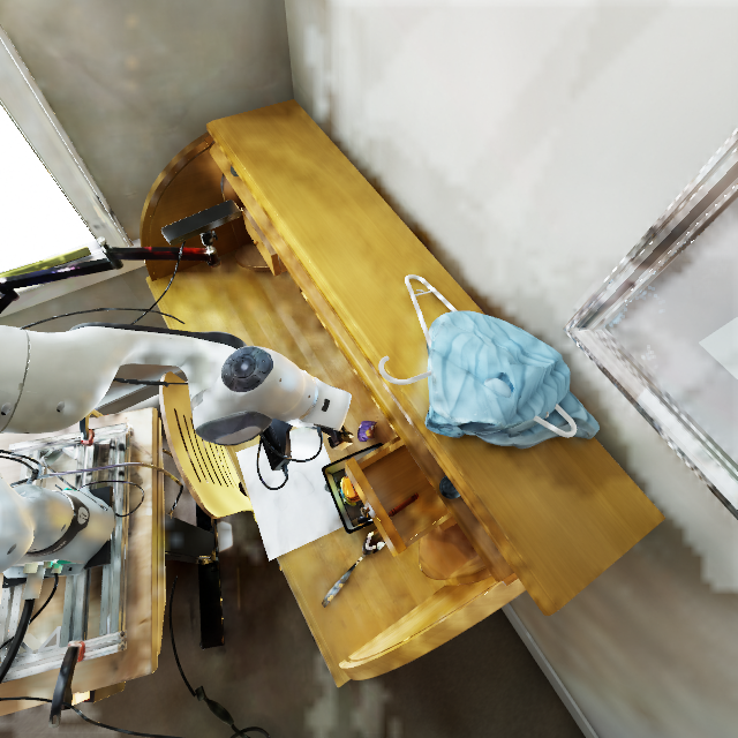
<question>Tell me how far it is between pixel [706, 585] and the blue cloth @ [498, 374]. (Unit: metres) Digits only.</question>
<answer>0.501</answer>
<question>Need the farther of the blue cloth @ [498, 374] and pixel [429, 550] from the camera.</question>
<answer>pixel [429, 550]</answer>
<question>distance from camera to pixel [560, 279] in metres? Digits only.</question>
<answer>0.652</answer>
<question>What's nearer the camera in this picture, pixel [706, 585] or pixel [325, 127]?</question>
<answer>pixel [706, 585]</answer>
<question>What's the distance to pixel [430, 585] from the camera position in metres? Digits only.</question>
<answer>0.946</answer>
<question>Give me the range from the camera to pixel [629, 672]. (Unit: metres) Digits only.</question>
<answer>1.011</answer>
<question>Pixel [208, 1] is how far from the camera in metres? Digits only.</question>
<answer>0.927</answer>
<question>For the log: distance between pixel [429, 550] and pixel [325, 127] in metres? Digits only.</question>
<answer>1.126</answer>
